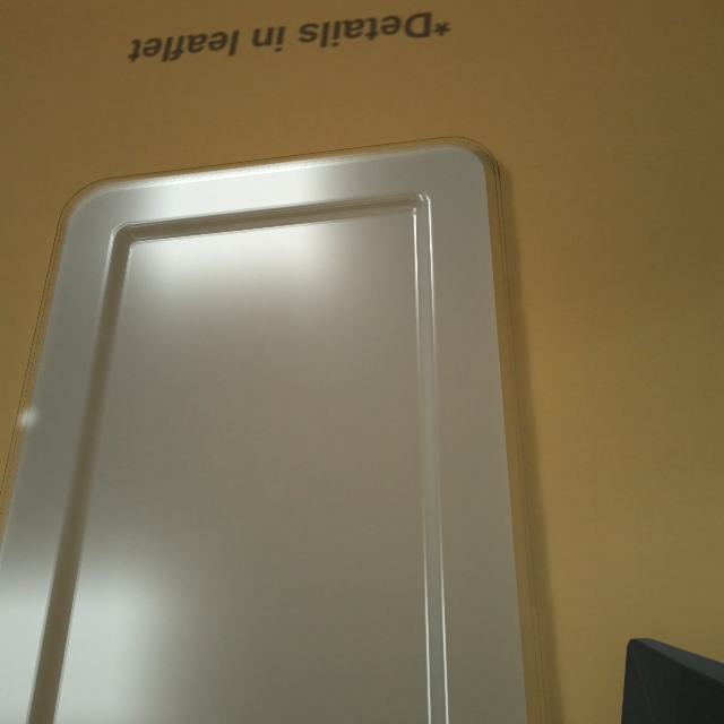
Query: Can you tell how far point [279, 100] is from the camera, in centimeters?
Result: 24.8 centimeters
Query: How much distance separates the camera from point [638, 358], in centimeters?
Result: 19.0 centimeters
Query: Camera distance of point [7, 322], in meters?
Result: 0.228 meters
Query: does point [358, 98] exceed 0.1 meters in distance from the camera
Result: yes
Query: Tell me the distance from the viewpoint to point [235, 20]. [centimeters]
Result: 26.7 centimeters
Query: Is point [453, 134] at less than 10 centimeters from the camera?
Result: no
